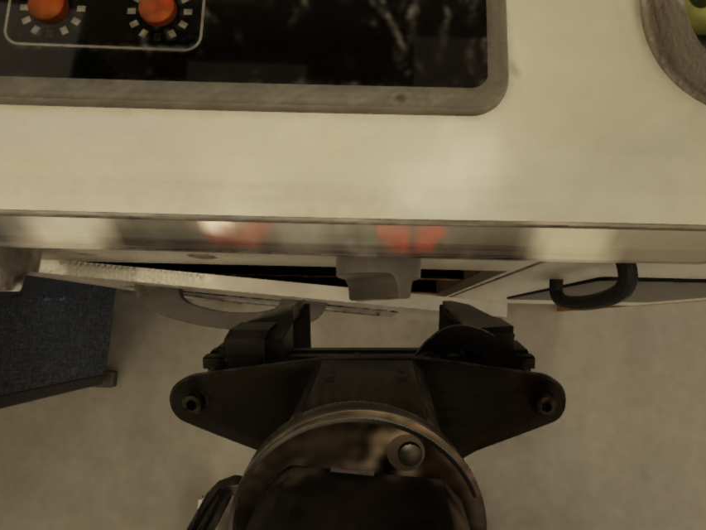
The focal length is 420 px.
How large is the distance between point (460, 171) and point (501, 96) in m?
0.030

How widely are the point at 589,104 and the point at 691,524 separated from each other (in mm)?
953

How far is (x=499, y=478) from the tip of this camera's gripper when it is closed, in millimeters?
734

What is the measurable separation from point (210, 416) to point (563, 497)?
0.853 metres

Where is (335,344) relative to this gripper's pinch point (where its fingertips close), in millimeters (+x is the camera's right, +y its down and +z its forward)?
(-40, 126, 631)

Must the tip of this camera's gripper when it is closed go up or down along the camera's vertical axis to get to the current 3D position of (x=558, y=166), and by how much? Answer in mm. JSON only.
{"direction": "up", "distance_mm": 62}

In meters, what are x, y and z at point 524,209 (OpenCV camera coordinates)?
(0.058, -0.019, 0.137)

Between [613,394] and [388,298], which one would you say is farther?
[613,394]

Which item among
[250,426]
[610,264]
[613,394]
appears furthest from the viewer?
[613,394]

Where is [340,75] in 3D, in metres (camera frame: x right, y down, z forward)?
(-0.004, -0.064, 0.142)

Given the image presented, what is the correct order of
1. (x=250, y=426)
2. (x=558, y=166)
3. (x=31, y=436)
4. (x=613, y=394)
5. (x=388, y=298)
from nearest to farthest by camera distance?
(x=250, y=426)
(x=558, y=166)
(x=388, y=298)
(x=613, y=394)
(x=31, y=436)

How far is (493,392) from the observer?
0.106 meters

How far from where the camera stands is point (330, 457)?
0.063 metres

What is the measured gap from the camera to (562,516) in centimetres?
73.7

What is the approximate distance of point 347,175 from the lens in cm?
14.2

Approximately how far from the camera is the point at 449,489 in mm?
60

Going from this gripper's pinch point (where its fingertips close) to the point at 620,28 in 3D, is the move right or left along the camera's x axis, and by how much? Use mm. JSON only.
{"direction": "right", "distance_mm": 88}

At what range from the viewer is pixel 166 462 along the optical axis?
2.597 feet

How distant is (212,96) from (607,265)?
0.672ft

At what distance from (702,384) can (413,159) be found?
0.932 metres

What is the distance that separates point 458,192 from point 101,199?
0.120 m

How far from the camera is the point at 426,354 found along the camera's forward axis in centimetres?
11.3

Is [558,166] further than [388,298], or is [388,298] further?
[388,298]

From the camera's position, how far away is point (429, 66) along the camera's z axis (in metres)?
0.141

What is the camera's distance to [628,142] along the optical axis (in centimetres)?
13.8

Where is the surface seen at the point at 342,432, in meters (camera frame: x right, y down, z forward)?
(-0.001, 0.025, 0.062)

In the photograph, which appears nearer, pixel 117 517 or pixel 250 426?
pixel 250 426
